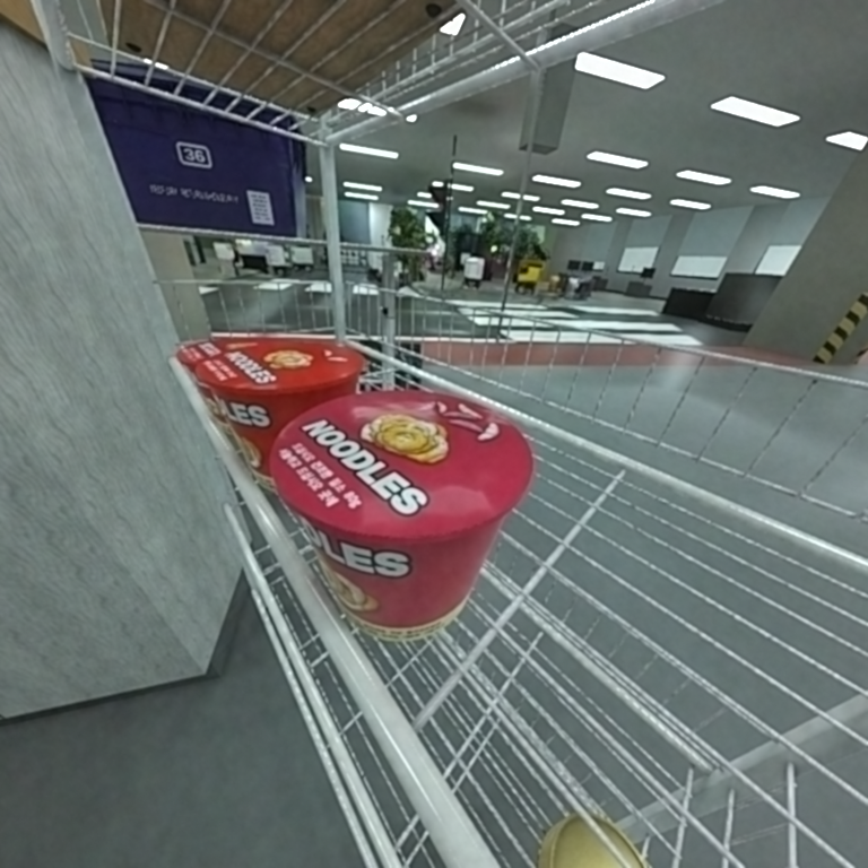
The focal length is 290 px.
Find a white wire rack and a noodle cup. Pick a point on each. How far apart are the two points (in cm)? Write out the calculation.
White wire rack: pixel (767, 761), depth ~ 22.7 cm
Noodle cup: pixel (442, 484), depth ~ 9.1 cm
Offset across the image ~ 35.1 cm
Depth offset = 22.7 - 9.1 = 13.6 cm
Distance = sqrt(offset across the image**2 + depth offset**2) = sqrt(35.1**2 + 13.6**2) = 37.6 cm
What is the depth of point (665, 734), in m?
0.295
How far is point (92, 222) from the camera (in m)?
0.345
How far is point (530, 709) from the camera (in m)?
0.566
